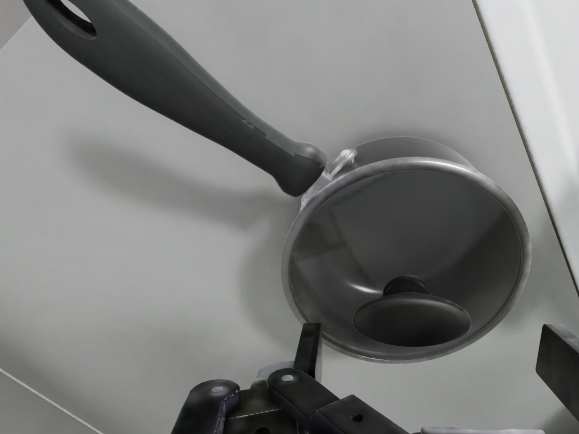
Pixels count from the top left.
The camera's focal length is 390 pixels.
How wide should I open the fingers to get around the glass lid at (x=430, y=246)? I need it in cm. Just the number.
15.1

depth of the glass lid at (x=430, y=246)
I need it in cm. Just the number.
21.8

